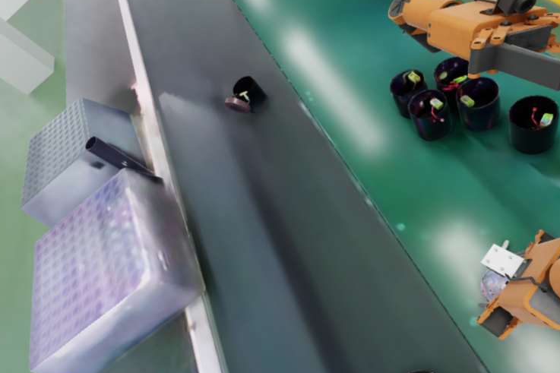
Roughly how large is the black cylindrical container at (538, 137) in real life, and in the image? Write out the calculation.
True span ≈ 9.0 cm
Edges: (533, 94), (533, 154)
Apparent span = 154 - 94 = 60 px
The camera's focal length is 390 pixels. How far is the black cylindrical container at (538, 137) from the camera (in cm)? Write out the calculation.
Depth = focal length * true span / apparent span = 390 * 9.0 / 60 = 58.5 cm
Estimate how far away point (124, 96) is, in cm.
134.5
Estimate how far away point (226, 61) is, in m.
1.147
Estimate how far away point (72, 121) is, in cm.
113.9
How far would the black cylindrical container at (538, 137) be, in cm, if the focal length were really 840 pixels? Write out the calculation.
Depth = focal length * true span / apparent span = 840 * 9.0 / 60 = 126.0 cm
